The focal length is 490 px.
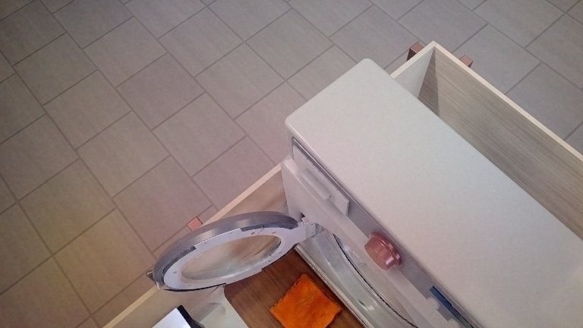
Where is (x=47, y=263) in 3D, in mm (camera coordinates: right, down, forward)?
(-964, 391, 1929)

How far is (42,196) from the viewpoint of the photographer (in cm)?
205.3

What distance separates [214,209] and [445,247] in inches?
61.02

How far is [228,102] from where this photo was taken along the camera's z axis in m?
2.200

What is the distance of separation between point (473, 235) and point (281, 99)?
5.666ft

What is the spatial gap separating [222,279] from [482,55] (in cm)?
183.2

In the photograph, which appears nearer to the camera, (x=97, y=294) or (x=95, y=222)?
(x=97, y=294)

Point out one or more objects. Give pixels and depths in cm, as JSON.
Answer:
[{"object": "washing machine door", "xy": [223, 254], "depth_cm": 76.9}, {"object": "washing machine soap drawer", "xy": [320, 185], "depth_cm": 60.6}, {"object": "washing machine dial", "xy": [382, 250], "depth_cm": 55.2}, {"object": "orange cloth", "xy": [312, 304], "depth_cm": 95.2}]

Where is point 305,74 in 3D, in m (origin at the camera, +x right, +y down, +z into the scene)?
(0.064, -0.409, 2.239)

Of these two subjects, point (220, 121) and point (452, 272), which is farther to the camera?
point (220, 121)

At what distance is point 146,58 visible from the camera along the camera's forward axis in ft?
7.638

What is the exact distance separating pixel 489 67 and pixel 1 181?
7.197 ft

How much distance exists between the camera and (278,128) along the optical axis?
6.981 feet

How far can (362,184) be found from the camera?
550 millimetres

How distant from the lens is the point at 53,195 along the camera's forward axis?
2052mm

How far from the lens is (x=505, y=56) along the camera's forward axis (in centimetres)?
222.1

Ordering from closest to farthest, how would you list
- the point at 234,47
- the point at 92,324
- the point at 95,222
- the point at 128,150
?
1. the point at 92,324
2. the point at 95,222
3. the point at 128,150
4. the point at 234,47

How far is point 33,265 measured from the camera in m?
1.928
